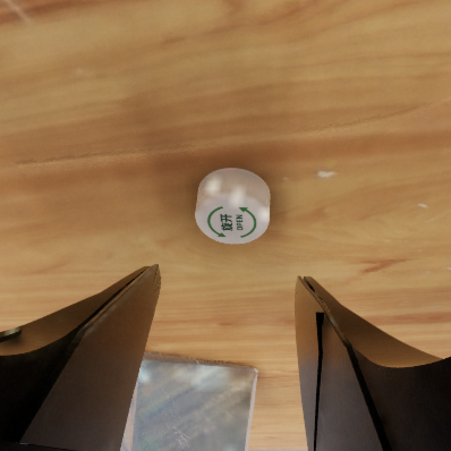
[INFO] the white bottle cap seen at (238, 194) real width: 0.029 meters
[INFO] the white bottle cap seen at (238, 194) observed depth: 0.144 meters
